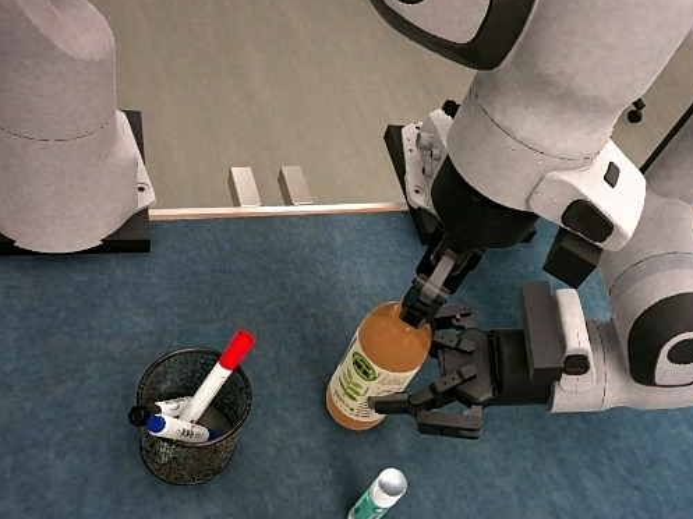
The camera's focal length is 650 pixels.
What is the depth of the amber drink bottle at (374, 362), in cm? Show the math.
True size ≈ 6.2 cm
Edge pixels: (350, 345), (405, 384)
Size in the image = sqrt((405 - 350)^2 + (384 - 345)^2) = 67 px
Depth = focal length * true size / size in the image = 650 * 6.2 / 67 = 60.1 cm
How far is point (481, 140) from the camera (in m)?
0.38
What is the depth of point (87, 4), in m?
0.55
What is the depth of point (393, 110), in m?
2.25
